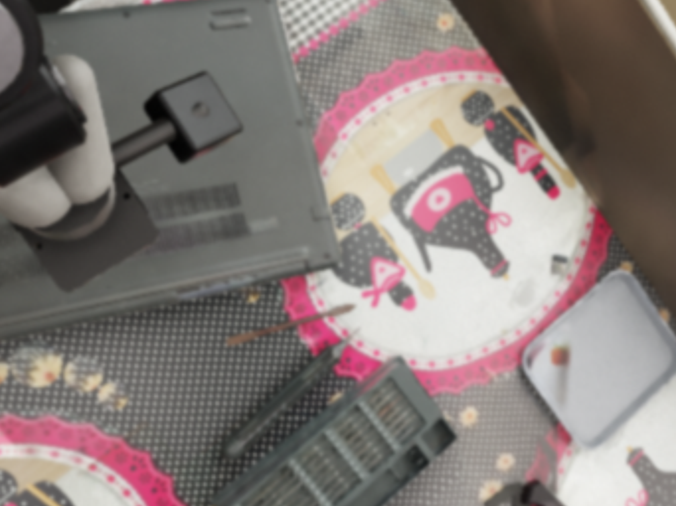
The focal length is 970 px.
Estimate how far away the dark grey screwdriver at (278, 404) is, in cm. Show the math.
Real span ≈ 13.8 cm
Opposite edges: (223, 457), (345, 340)
Span in pixels = √((345 - 223)² + (457 - 340)²) = 169 px
Depth = focal length × real span / span in pixels = 970 × 13.8 / 169 = 79.2 cm
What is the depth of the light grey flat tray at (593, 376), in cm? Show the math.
Real span ≈ 12.4 cm
Opposite edges: (563, 312), (644, 405)
Span in pixels = √((644 - 563)² + (405 - 312)²) = 123 px
Depth = focal length × real span / span in pixels = 970 × 12.4 / 123 = 97.8 cm
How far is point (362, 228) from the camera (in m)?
0.85
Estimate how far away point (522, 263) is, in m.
0.91
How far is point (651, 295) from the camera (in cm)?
96.0
